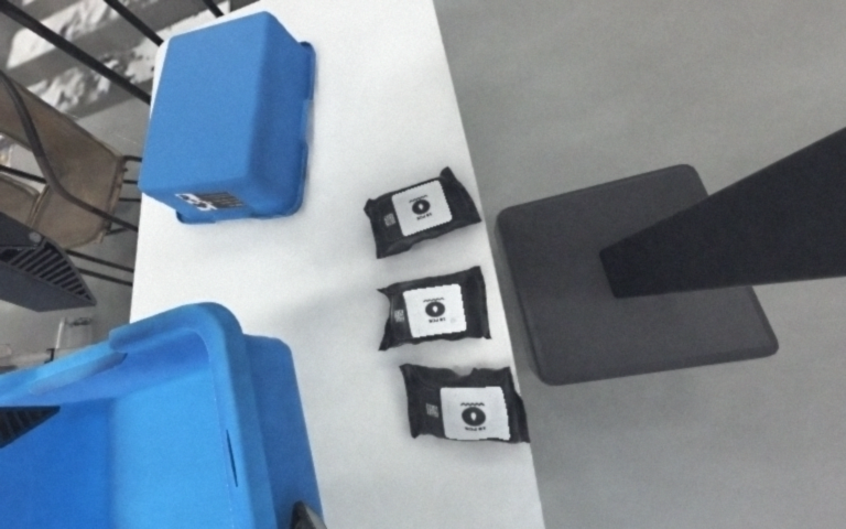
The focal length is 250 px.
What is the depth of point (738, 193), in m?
0.355
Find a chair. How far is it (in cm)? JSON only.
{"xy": [91, 203], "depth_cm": 102.2}
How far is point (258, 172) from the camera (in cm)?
33.7
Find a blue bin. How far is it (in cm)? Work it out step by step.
Pixel: (223, 75)
Edge pixels: (218, 220), (237, 17)
Size in the image = √((237 − 218)² + (220 − 17)²) = 204 px
Physical size ≈ 30.2 cm
Distance = focal length × physical size ÷ size in the image = 250 × 30.2 ÷ 204 = 37.0 cm
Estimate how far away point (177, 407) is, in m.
0.214
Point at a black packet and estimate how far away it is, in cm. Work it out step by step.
Pixel: (499, 407)
Edge pixels: (407, 402), (524, 405)
Size in the image = √((524 − 407)² + (405 − 402)²) = 117 px
Physical size ≈ 12.4 cm
Distance = focal length × physical size ÷ size in the image = 250 × 12.4 ÷ 117 = 26.5 cm
